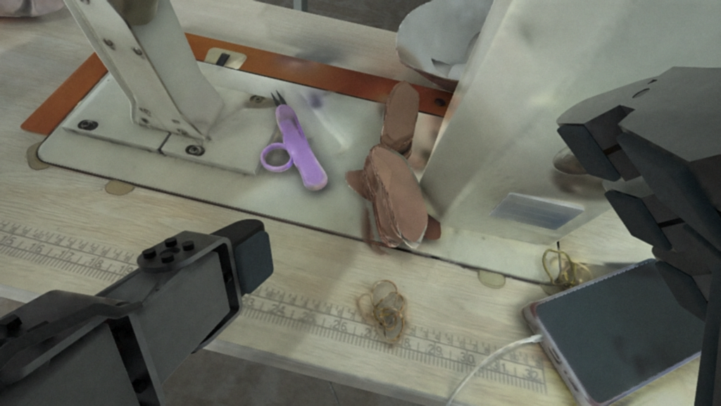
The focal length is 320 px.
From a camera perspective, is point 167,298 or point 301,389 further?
point 301,389

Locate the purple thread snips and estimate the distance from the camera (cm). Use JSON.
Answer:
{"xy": [290, 120], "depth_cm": 33.6}

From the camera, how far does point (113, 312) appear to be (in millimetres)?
73

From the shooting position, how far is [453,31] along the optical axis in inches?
18.41

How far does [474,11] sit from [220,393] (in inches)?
41.10

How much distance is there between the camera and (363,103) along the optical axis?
15.25 inches

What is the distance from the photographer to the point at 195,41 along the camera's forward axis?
413 millimetres

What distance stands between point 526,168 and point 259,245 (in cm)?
18.2

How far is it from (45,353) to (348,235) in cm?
24.4

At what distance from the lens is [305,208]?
0.312 meters

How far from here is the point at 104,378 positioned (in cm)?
7.8

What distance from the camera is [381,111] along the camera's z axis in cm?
38.5

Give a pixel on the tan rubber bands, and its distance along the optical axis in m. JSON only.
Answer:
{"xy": [384, 324], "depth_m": 0.248}

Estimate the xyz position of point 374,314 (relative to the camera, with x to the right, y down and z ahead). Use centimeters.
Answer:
(1.1, 8.9, 25.8)

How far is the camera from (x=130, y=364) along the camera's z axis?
9.0cm

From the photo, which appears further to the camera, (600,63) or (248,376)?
(248,376)

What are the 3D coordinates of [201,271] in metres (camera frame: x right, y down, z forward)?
(-0.053, 0.023, 0.108)

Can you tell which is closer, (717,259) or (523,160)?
(717,259)

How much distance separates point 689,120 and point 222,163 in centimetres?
32.6
